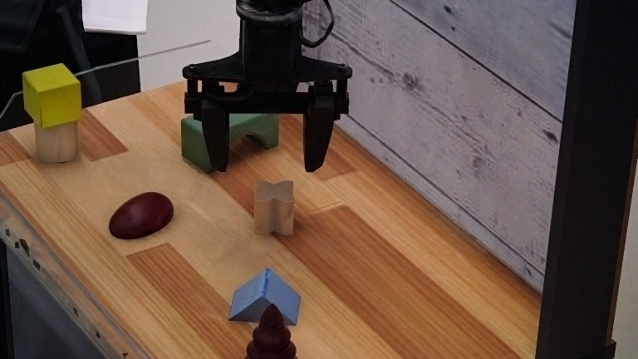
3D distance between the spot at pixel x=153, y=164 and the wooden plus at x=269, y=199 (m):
0.1
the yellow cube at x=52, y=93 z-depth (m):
1.2
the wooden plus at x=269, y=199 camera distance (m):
1.1
